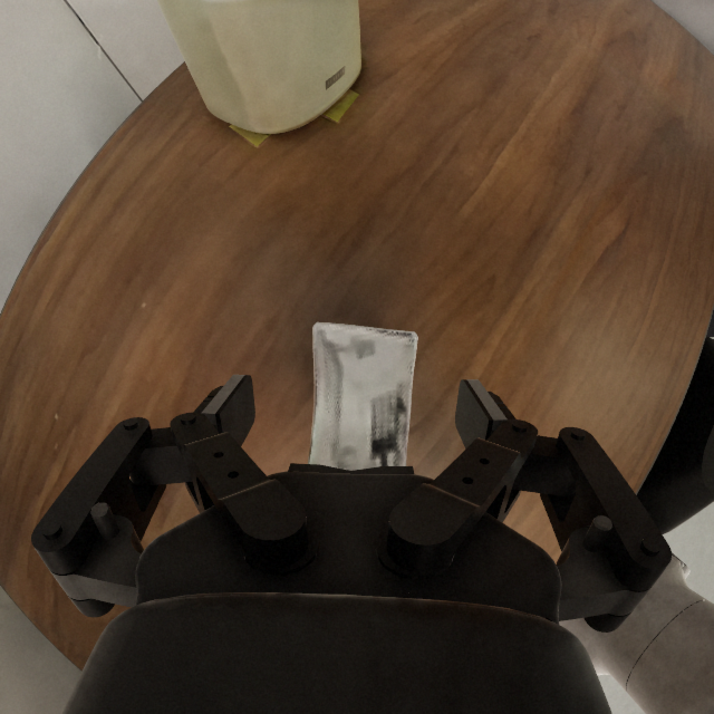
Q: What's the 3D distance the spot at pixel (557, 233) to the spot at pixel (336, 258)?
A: ~174 mm
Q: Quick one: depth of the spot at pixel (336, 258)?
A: ~244 mm
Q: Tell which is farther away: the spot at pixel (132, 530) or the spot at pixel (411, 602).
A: the spot at pixel (132, 530)
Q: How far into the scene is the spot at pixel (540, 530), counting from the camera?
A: ~232 mm
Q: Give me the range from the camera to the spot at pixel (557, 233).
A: ~245 mm
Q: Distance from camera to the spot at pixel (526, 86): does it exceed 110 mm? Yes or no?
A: yes
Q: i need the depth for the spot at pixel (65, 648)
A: ~224 mm
